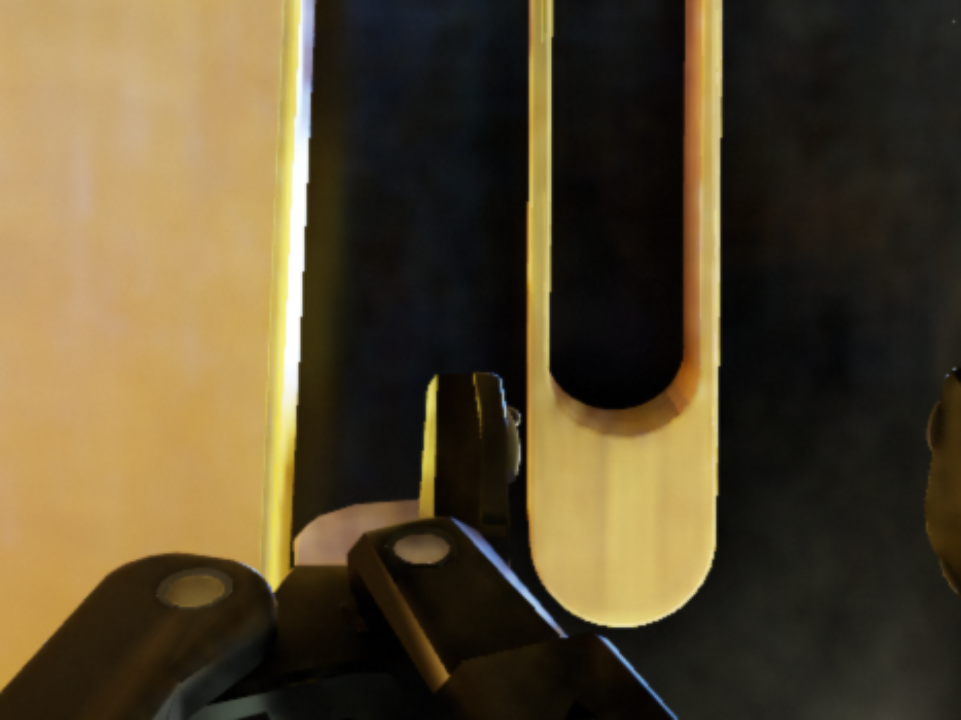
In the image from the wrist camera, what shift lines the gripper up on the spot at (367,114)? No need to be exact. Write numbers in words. Left by four centimetres, then up by three centimetres.
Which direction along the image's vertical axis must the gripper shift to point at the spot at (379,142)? Up.
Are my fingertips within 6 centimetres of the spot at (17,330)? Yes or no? No.
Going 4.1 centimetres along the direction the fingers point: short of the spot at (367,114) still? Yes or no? Yes.
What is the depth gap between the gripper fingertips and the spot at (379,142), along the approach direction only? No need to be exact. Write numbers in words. Five centimetres.
